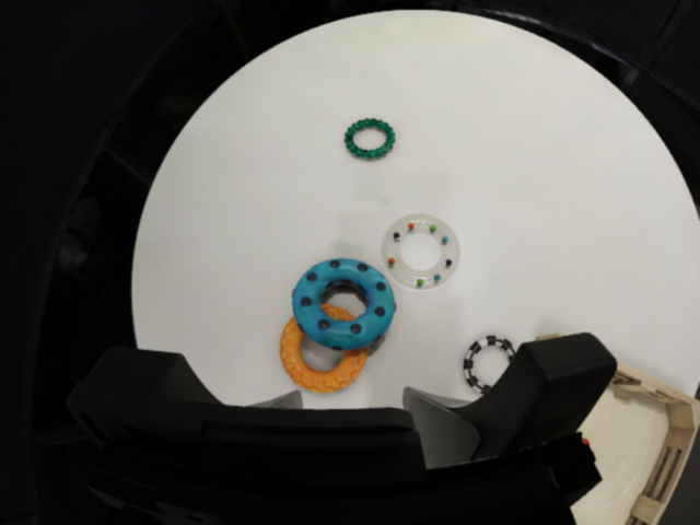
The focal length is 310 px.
[request] Given 0.64 m, is the orange ring at pixel [304, 378] nearer the camera than that? (yes/no)
[reply] yes
[request] whether the clear ring at pixel [392, 247] is farther from the viewer than the dark green ring at pixel [386, 130]
(yes/no)
[reply] no
[request] How far does the orange ring at pixel [304, 378] sit from the blue ring at pixel [364, 335]?
[reply] about 0.076 m
[request] Determine whether the blue ring at pixel [364, 335] is positioned farther from the camera than the spot at [234, 93]. (yes/no)
[reply] no
